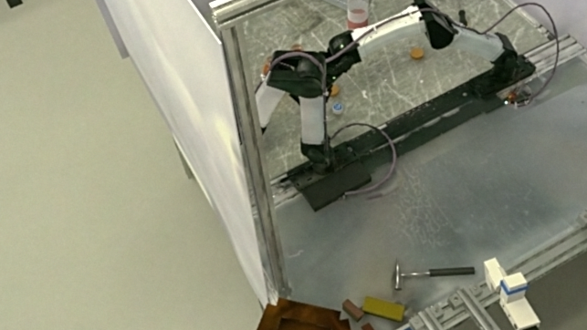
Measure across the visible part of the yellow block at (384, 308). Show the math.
True span ~ 9.7 cm
Edges: (363, 303), (403, 314)
Span in pixels = sqrt((403 - 363)**2 + (314 - 303)**2) = 41 px
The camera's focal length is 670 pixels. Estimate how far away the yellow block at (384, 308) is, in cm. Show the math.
Distance = focal length * true span / span in pixels = 670 * 9.7 / 41 = 158.5 cm
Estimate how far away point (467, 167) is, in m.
1.82
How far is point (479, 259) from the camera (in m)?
1.67
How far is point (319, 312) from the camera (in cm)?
159.1
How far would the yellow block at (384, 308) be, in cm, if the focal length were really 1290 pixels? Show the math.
Distance = focal length * true span / span in pixels = 1290 * 9.7 / 41 = 305.2 cm
